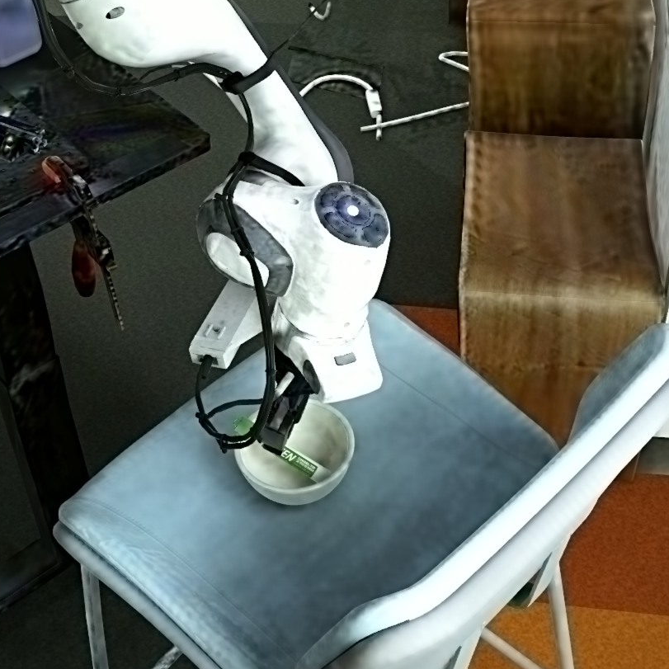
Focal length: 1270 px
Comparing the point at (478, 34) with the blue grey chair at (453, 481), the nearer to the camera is the blue grey chair at (453, 481).
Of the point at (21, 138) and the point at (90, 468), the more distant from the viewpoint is the point at (90, 468).
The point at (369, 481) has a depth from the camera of 1.43 metres.
